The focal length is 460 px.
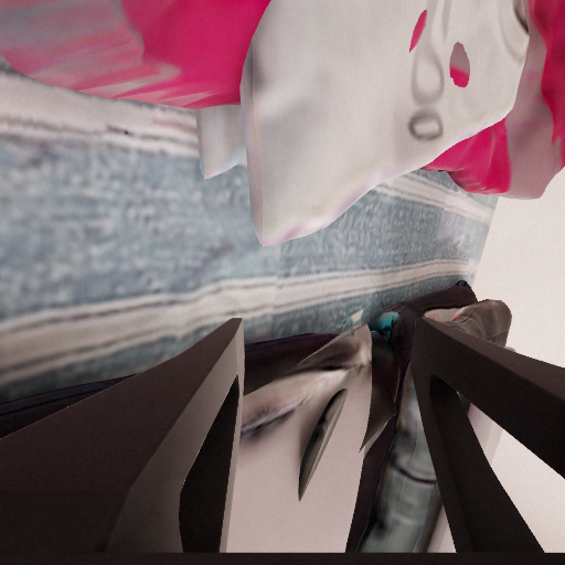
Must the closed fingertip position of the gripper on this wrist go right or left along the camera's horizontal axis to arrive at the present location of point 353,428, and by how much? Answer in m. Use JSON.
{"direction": "right", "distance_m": 0.035}

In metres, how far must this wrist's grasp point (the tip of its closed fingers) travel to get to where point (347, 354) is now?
0.187

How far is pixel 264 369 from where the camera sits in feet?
0.745

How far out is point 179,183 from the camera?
17.3 centimetres

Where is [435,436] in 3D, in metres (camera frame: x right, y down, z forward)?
(0.033, 0.033, 0.099)

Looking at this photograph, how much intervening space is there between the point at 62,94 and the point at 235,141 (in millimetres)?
62

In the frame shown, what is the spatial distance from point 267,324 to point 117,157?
0.130m

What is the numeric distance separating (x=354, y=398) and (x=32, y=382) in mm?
204

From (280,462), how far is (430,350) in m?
0.145

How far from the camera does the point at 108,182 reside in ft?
0.488

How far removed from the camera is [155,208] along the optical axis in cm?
16.7

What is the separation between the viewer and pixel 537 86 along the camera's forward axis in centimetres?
45.9

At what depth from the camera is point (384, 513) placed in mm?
379

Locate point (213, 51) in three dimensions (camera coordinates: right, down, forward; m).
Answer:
(-0.019, -0.065, 0.131)

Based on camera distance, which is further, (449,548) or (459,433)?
(449,548)

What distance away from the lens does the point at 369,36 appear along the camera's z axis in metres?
0.149

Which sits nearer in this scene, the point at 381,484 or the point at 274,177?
the point at 274,177

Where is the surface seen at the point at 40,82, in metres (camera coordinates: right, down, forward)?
(-0.064, -0.053, 0.123)

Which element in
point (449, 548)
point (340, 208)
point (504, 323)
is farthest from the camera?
point (504, 323)

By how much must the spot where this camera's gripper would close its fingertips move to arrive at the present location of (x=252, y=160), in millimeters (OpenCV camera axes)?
(-21, -54, 37)

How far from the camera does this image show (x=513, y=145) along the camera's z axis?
1.488 feet

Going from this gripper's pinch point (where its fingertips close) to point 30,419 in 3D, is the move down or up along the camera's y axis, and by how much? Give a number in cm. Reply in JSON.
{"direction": "down", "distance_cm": 2.5}

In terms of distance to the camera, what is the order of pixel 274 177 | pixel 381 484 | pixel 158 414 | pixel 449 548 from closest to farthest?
pixel 158 414 < pixel 274 177 < pixel 449 548 < pixel 381 484

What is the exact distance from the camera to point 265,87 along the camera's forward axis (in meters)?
0.140

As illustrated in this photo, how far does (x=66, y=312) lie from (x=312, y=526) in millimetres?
189

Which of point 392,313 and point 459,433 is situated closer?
point 459,433
